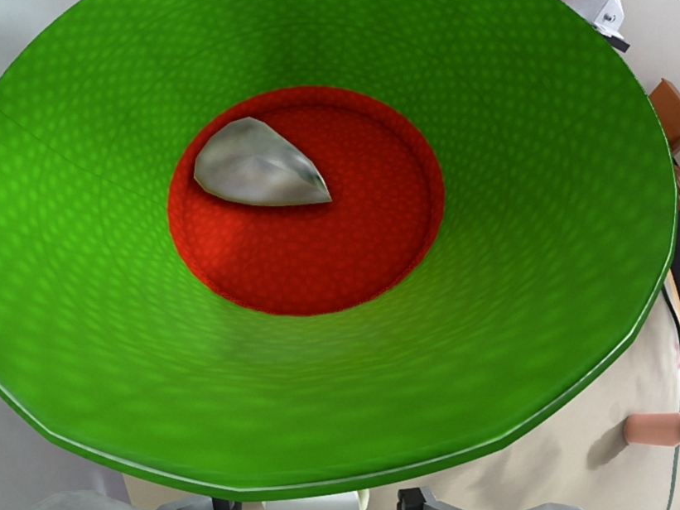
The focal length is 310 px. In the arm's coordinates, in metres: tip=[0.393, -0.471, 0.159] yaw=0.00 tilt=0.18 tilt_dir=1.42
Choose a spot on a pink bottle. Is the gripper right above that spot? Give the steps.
Pink bottle: pixel (648, 433)
Where the gripper would land: (321, 461)
Error right in the picture ≈ 0.316 m
Error up in the picture ≈ -0.026 m, after correcting for the viewing angle (in raw pixels, the point is above the landing spot)
Picture right, in the arm's axes = (cos(yaw), sin(yaw)) = (cos(0.00), sin(0.00)) = (1.000, 0.000)
Picture up, in the arm's axes = (-sin(yaw), cos(yaw)) = (0.000, 1.000)
Move = error right * picture right + error up * picture up = 0.316 * (1.000, 0.000) + (-0.026) * (0.000, 1.000) = (0.316, -0.026) m
New position = tip + move = (0.393, -0.471) + (0.316, -0.026) = (0.709, -0.497) m
Length of the move = sqrt(0.316^2 + (-0.026)^2) = 0.317 m
Lined up (within 0.02 m)? 0.317 >= 0.02, so no
